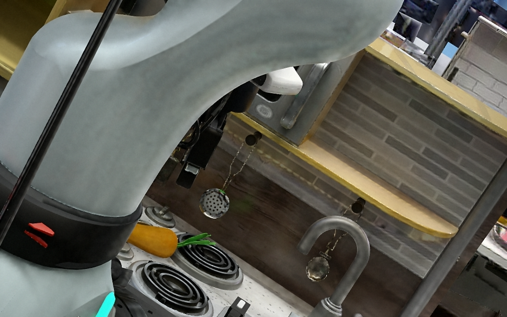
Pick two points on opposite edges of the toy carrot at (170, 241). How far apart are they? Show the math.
Actual size: about 4.0 cm
Endpoints: (169, 257), (172, 230)
Apparent size = sqrt((172 - 169)^2 + (257 - 230)^2) = 27 px
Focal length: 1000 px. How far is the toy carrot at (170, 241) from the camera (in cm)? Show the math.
Depth = focal length * actual size / apparent size = 1000 * 4.0 / 27 = 148.1 cm
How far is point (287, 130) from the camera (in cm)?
141.7
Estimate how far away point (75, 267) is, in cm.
61.2
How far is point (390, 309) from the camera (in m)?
1.59
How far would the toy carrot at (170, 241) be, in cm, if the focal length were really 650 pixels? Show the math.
Depth = focal length * actual size / apparent size = 650 * 4.0 / 27 = 96.3 cm
